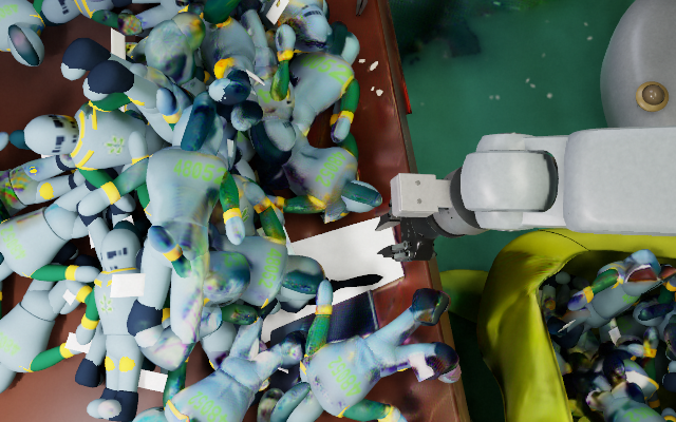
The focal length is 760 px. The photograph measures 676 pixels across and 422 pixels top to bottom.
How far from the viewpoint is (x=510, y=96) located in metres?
1.828

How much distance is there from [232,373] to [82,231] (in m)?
0.297

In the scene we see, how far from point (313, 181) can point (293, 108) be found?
10.9 cm

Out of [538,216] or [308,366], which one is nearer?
[538,216]

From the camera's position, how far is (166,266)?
0.919 meters

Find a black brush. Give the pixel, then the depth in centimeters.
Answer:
[358,281], 109.9 centimeters

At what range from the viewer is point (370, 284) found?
110.0cm

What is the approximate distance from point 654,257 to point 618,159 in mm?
785

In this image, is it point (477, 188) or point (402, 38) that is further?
point (402, 38)

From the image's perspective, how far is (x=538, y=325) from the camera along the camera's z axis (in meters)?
1.301

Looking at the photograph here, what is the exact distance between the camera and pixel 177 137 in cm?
94.4

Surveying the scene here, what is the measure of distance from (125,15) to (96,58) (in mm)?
341

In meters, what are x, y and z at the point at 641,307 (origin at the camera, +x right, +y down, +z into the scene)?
(0.562, 0.179, 1.413)

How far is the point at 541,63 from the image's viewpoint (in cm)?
184.0

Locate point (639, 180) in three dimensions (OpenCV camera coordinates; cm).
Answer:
(26.2, -2.6, 66.4)

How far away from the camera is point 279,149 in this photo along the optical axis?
3.488 feet

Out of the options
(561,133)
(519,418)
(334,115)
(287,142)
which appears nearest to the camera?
(287,142)

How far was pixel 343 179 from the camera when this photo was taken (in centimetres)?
109.3
